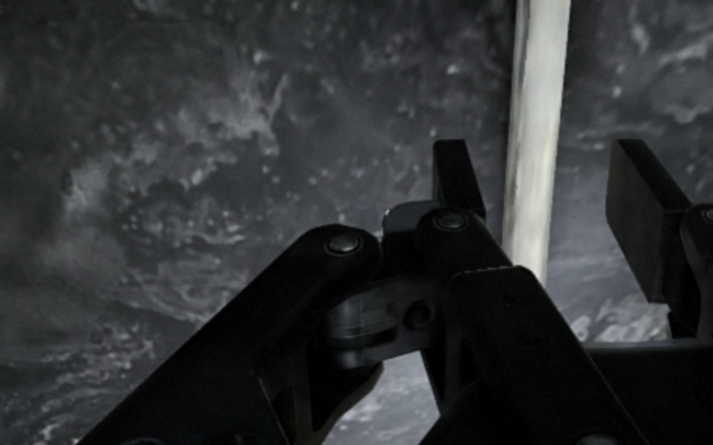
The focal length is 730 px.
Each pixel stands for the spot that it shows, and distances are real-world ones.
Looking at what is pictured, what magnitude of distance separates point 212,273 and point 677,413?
158mm

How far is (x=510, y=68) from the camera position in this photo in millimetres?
187

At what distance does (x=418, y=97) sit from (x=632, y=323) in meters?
0.101

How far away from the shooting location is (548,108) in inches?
6.98

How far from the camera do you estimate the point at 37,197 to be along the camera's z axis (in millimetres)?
213

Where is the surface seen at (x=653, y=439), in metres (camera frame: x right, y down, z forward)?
(0.034, 0.024, 0.082)

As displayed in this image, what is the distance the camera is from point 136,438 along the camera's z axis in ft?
0.279

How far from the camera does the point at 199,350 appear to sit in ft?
0.319

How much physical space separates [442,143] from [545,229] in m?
0.054

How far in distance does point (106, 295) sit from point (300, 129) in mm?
79

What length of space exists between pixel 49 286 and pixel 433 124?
122 millimetres

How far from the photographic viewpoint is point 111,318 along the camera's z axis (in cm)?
23.2

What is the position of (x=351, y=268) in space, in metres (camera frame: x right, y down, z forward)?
(0.000, 0.007, 0.114)

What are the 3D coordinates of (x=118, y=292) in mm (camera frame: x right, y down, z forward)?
(-68, 19, 228)

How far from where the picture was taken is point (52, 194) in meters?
0.213

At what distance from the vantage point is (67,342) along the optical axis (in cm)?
23.7

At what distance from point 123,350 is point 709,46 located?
7.59 inches

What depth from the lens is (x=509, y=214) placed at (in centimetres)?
19.6
